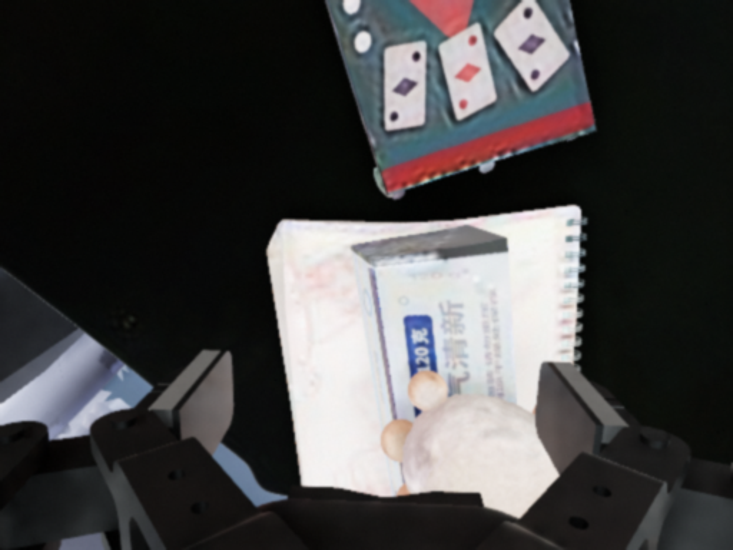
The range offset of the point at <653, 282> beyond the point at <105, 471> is 180 millimetres.
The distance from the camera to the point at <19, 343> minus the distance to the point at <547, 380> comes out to 332 millimetres.
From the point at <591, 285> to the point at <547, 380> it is 153 millimetres.
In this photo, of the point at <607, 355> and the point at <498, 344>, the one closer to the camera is the point at <498, 344>.
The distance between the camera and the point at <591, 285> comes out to 269 millimetres.
